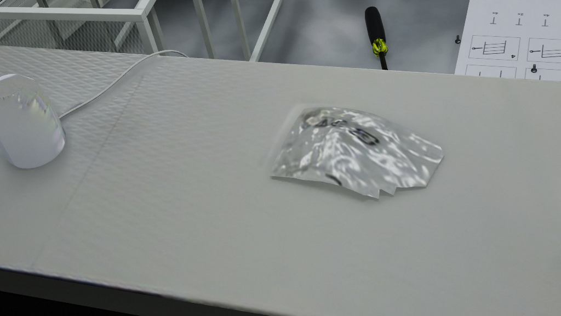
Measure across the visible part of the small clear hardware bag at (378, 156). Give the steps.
True span ≈ 14.4 cm
Edge pixels: (286, 137), (435, 168)
Span in the image = √((435 - 286)² + (168 - 137)²) = 152 px
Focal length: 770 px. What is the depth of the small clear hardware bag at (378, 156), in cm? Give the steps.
Distance = focal length · true span / span in the image = 770 · 14.4 / 152 = 72.9 cm
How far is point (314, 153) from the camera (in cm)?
70.3
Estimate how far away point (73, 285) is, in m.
0.67
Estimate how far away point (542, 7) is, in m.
1.32
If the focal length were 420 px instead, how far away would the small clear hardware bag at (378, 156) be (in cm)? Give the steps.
Distance = focal length · true span / span in the image = 420 · 14.4 / 152 = 39.8 cm
